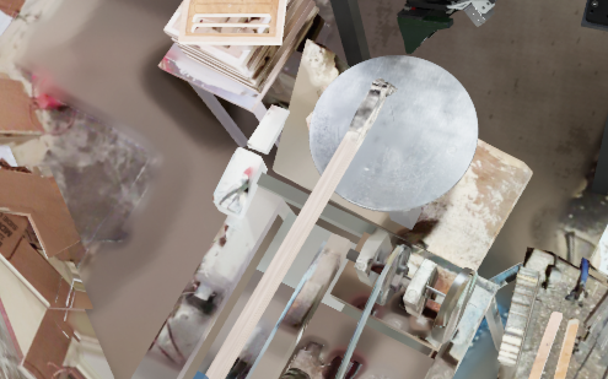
How far is the spot at 246,59 from where the picture was taken? (in m) Tell me briefly.
Estimated at 2.53 m.
What distance separates the spot at 71,348 from the camera? (in m) Tell me briefly.
Maybe 3.05 m.
From this vantage point, how far off is the spot at 221,1? (in m) Tell me briefly.
Estimated at 2.57 m.
